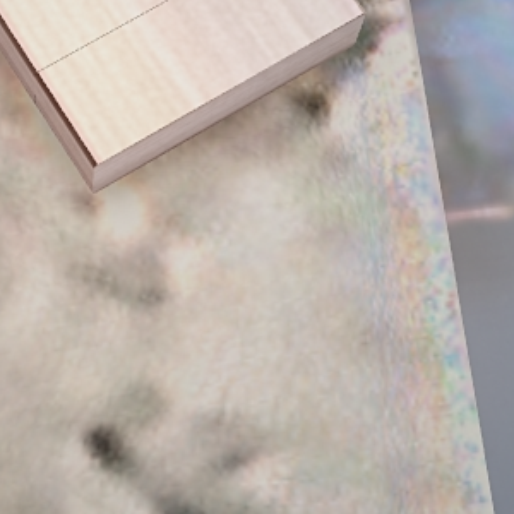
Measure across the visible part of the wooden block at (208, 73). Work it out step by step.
Physical size ≈ 3.1 cm
Edge pixels: (168, 1), (232, 114)
Apparent size = sqrt((232 - 168)^2 + (114 - 1)^2) = 130 px
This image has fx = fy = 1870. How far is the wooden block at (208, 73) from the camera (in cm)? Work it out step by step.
Distance = focal length * physical size / apparent size = 1870 * 3.1 / 130 = 44.6 cm
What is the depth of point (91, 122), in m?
0.414
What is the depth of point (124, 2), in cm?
42.5
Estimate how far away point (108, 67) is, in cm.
41.9
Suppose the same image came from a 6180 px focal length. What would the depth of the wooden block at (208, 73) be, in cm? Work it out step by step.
Distance = focal length * physical size / apparent size = 6180 * 3.1 / 130 = 147.4 cm
